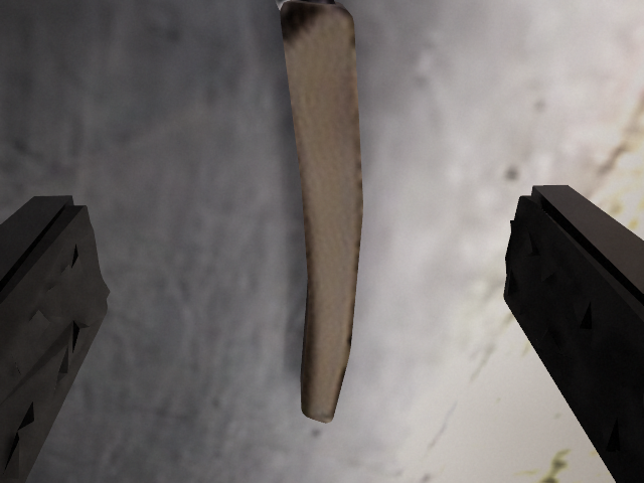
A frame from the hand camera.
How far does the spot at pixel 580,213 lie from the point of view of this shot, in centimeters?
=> Maybe 6.4 centimeters.
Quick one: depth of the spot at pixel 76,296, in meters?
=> Roughly 0.063 meters from the viewpoint.
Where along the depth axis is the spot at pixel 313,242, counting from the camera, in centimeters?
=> I'd estimate 10.1 centimeters.
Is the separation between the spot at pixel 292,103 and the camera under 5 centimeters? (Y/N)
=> N
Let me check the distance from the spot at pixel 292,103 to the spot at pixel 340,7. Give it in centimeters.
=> roughly 1.6 centimeters
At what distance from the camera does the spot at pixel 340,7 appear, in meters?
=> Roughly 0.084 meters from the viewpoint.
